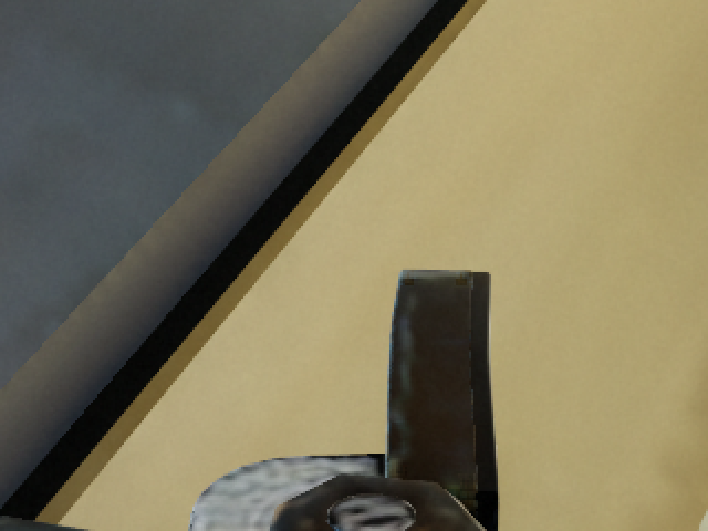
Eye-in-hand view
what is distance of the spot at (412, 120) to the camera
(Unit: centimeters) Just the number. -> 29.0
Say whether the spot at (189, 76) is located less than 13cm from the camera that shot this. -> No
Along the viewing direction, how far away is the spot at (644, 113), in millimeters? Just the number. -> 312
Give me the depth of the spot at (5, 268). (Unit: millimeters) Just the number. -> 224
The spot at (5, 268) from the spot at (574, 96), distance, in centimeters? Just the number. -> 11.2
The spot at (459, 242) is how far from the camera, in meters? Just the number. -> 0.277
